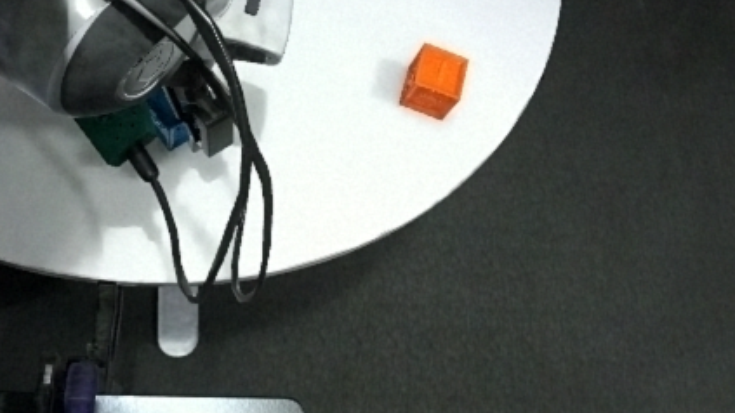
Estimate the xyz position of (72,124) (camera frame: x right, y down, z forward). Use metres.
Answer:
(-0.292, -0.081, 0.633)

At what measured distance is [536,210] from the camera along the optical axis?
163.1 cm

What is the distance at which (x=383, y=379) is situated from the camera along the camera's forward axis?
4.571 ft

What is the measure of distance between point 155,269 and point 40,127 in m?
0.181

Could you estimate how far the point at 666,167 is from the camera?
178.7cm

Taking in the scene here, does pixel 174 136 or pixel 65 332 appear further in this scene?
pixel 65 332

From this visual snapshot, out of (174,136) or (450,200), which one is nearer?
(174,136)

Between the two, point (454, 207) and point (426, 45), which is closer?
point (426, 45)

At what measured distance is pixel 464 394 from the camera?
1433 mm

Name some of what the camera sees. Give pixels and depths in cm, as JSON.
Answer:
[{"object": "orange block", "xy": [433, 66], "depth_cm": 70.7}]

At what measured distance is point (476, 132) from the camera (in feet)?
2.477

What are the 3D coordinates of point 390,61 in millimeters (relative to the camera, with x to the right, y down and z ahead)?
(26, -167, 754)

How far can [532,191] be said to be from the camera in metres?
1.645

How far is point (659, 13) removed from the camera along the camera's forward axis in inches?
77.40

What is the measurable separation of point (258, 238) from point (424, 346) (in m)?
0.872

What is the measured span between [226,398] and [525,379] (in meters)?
1.052

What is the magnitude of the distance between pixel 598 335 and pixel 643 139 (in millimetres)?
570

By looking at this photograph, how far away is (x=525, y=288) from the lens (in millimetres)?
1555
